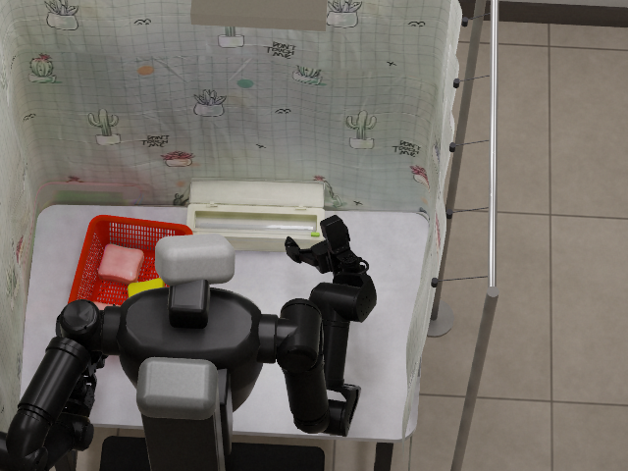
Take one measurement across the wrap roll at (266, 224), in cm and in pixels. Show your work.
True span: about 29.5 cm
Opposite edges: (195, 222), (315, 226)
Span in pixels = sqrt((315 - 195)^2 + (226 - 222)^2) = 120 px
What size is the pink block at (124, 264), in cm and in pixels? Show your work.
True span: about 9.8 cm
Opposite edges: (101, 260), (140, 268)
Span in pixels = sqrt((140 - 101)^2 + (268 - 260)^2) = 40 px
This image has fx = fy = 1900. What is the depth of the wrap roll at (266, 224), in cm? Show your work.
Depth = focal length * true span / span in pixels = 1900 * 29.5 / 120 = 467.1 cm
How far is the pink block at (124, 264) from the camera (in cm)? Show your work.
Depth = focal length * true span / span in pixels = 1900 * 9.8 / 40 = 465.5 cm
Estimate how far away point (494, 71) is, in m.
3.578
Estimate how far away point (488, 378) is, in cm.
533.7
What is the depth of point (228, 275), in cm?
388.2
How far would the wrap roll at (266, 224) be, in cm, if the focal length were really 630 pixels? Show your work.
Depth = focal length * true span / span in pixels = 630 * 29.5 / 120 = 154.9 cm
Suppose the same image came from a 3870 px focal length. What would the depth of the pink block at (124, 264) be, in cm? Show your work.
Depth = focal length * true span / span in pixels = 3870 * 9.8 / 40 = 948.1 cm
